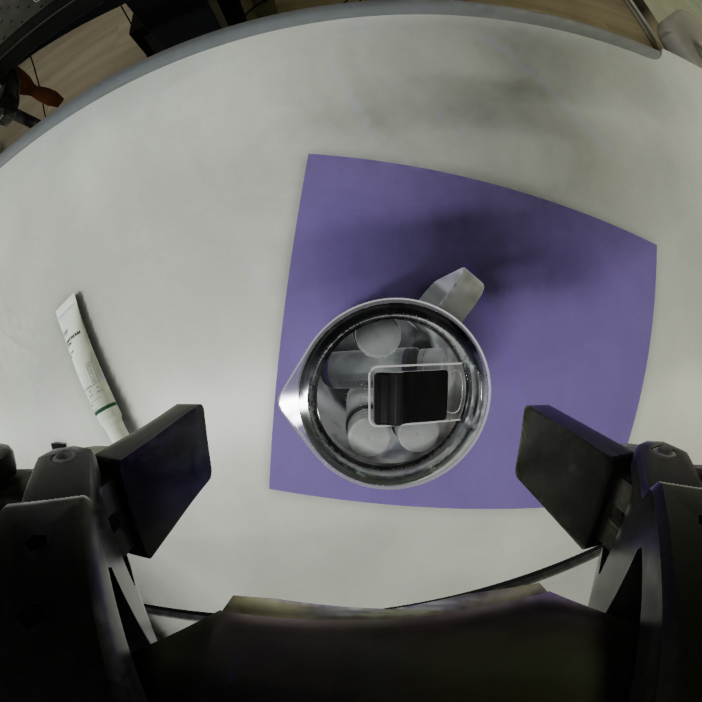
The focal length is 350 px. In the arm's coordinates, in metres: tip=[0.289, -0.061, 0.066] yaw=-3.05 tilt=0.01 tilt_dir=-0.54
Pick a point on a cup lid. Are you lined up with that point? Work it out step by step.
Cup lid: pixel (369, 375)
Where the gripper would land: (360, 388)
Gap right in the image ≈ 0.004 m
Gap up in the image ≈ 0.006 m
Image right, in the arm's axes = (cos(yaw), sin(yaw)) = (cos(-3.05), sin(-3.05)) = (-0.996, -0.091)
Image up, in the arm's axes = (-sin(yaw), cos(yaw)) = (0.091, -0.996)
Move = gap right × image right + gap up × image up = 0.004 × (-0.996, -0.091) + 0.006 × (0.091, -0.996) = (-0.003, -0.006) m
New position = tip + move = (0.289, -0.061) + (-0.003, -0.006) = (0.286, -0.067) m
Distance to move = √((-0.003)² + (-0.006)²) = 0.007 m
Lined up (within 0.02 m)? 0.007 < 0.02, so yes
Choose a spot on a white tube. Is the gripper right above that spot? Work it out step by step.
White tube: pixel (89, 360)
Where the gripper would land: (360, 388)
Gap right in the image ≈ -0.226 m
Gap up in the image ≈ -0.001 m
Image right, in the arm's axes = (cos(yaw), sin(yaw)) = (cos(-3.05), sin(-3.05)) = (-0.996, -0.091)
Image up, in the arm's axes = (-sin(yaw), cos(yaw)) = (0.091, -0.996)
Move = gap right × image right + gap up × image up = -0.226 × (-0.996, -0.091) + (-0.001) × (0.091, -0.996) = (0.225, 0.022) m
New position = tip + move = (0.289, -0.061) + (0.225, 0.022) = (0.514, -0.039) m
Distance to move = √(0.225² + 0.022²) = 0.226 m
Lined up (within 0.02 m)? 0.226 ≥ 0.02, so no
